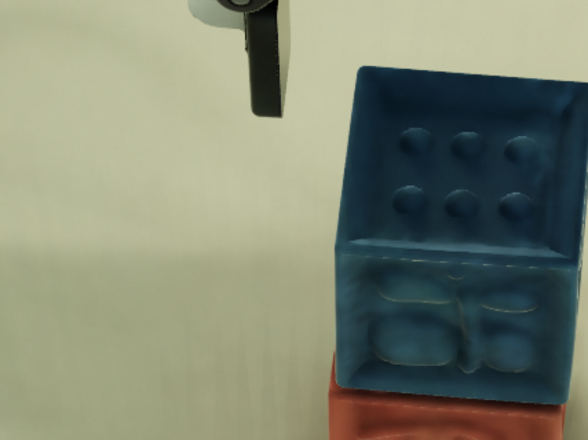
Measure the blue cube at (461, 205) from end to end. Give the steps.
Real size ≈ 7.5 cm
Endpoints: (446, 395), (473, 74)
Size in pixels = √((473 − 446)² + (395 − 74)²) = 322 px
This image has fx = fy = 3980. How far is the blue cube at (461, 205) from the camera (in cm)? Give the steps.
Depth = focal length × real size ÷ size in pixels = 3980 × 7.5 ÷ 322 = 92.7 cm
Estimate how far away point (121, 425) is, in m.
0.986
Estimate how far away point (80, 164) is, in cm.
103.8
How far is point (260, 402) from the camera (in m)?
0.992
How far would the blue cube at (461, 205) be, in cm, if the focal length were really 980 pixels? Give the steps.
Depth = focal length × real size ÷ size in pixels = 980 × 7.5 ÷ 322 = 22.8 cm
